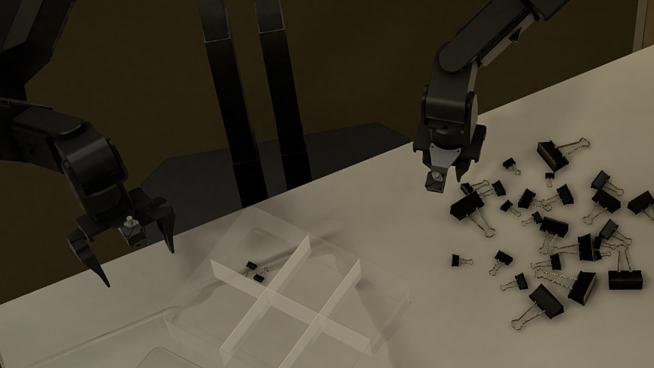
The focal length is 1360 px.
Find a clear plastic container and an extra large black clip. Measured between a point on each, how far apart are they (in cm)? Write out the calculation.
Clear plastic container: at (348, 318), depth ≈ 209.0 cm
Extra large black clip: at (547, 153), depth ≈ 222.6 cm
Offset across the image ≈ 41.7 cm
Depth offset = 222.6 − 209.0 = 13.6 cm
Distance = √(offset across the image² + depth offset²) = √(41.7² + 13.6²) = 43.9 cm
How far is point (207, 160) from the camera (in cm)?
304.6
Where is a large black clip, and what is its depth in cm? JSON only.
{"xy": [586, 243], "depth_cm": 211.9}
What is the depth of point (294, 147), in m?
2.566
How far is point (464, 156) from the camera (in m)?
2.039
